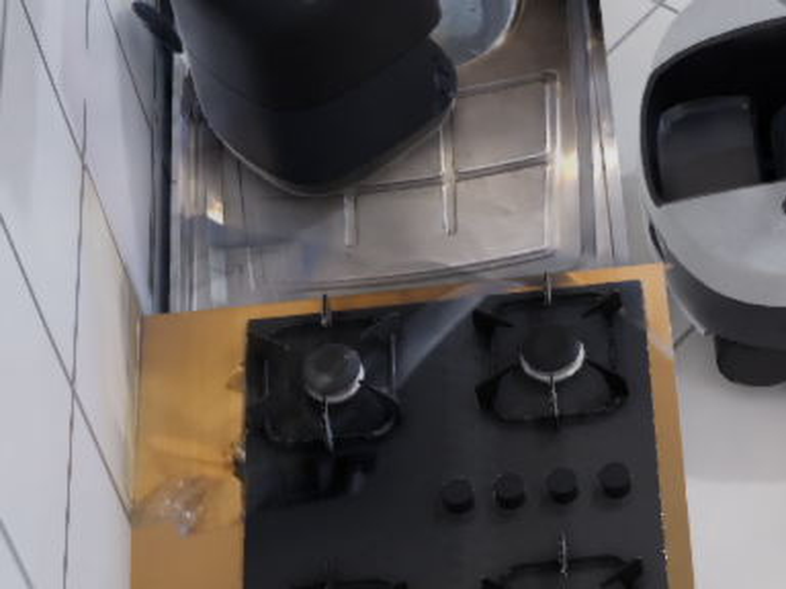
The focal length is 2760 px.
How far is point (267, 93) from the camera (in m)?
3.14
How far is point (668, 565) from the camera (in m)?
2.82
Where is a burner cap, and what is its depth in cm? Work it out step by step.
Location: (326, 363)
Edge pixels: (302, 369), (359, 369)
Apparent size = 359 − 302 = 57 px
Physical size ≈ 6.2 cm
Distance = focal length × physical size / apparent size = 2760 × 6.2 / 57 = 300.2 cm
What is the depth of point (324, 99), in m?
3.15
